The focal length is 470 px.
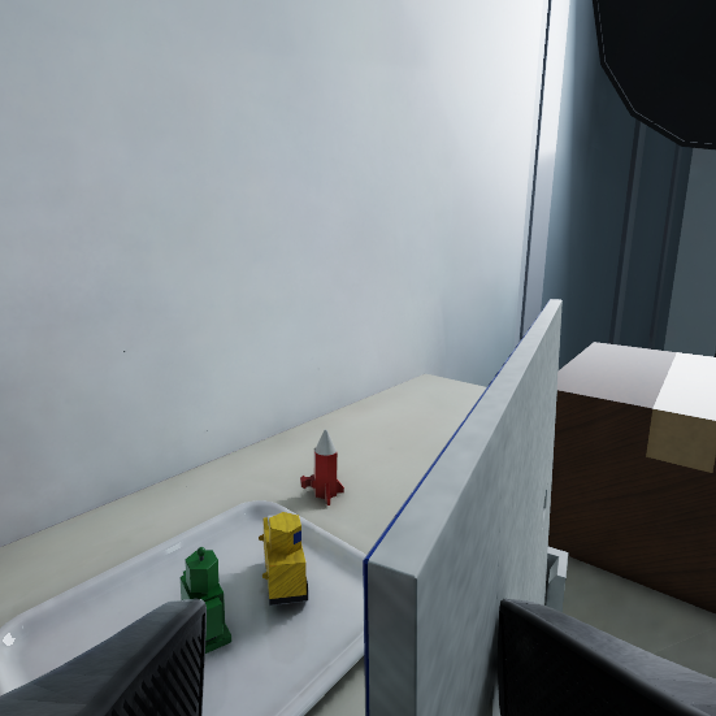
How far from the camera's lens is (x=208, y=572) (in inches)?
12.52

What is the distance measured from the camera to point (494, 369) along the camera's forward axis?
1309 mm

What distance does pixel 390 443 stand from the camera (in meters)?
0.672

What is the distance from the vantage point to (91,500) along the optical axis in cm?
47.6

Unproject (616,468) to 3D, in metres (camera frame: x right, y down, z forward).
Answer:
(0.207, 0.088, 0.423)

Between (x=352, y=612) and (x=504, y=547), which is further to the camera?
(x=352, y=612)

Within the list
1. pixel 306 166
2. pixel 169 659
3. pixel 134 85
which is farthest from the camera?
pixel 306 166

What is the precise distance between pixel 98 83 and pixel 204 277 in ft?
0.720

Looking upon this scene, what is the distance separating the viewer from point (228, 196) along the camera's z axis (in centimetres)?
54.2

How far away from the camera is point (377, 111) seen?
739 mm

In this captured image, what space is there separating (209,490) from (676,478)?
0.432 m

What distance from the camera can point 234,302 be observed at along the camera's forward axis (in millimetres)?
579

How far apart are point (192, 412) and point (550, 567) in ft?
1.400

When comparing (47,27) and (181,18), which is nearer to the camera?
(47,27)

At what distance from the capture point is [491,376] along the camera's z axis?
1.302 metres

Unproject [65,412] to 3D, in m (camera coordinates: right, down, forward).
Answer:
(-0.288, 0.053, 0.437)

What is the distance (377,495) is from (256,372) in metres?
0.225
